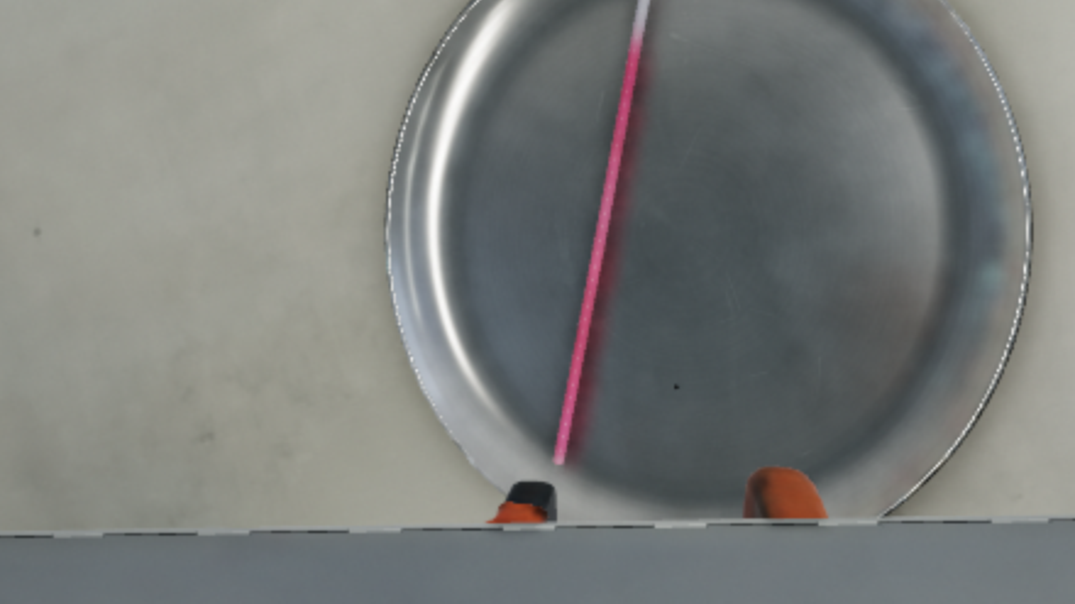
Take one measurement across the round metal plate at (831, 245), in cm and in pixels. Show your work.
Actual size: about 26.1 cm
Opposite edges: (386, 211), (1030, 201)
Apparent size = sqrt((1030 - 386)^2 + (211 - 201)^2) = 644 px
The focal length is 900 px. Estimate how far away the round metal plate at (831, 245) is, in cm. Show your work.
Depth = focal length * actual size / apparent size = 900 * 26.1 / 644 = 36.5 cm
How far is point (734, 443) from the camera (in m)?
0.36
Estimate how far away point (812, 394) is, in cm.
34.5
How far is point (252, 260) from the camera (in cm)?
43.6
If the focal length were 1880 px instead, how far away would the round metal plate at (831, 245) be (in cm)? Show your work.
Depth = focal length * actual size / apparent size = 1880 * 26.1 / 644 = 76.2 cm
